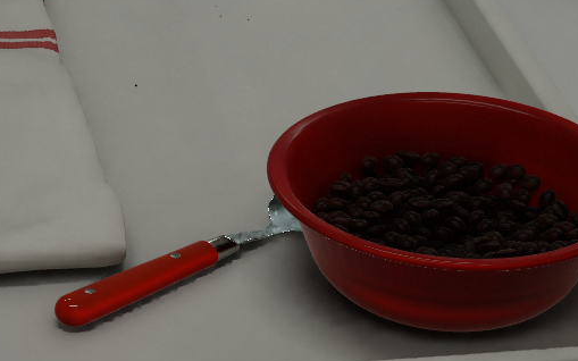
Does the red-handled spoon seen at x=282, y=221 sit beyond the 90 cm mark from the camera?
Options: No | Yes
Yes
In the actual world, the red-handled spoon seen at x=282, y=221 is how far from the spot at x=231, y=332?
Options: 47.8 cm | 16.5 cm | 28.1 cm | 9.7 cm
9.7 cm
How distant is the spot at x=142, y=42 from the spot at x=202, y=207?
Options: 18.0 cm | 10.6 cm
18.0 cm
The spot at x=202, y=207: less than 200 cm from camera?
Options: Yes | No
Yes
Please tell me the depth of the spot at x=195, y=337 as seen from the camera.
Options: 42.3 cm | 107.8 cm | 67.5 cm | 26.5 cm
107.8 cm
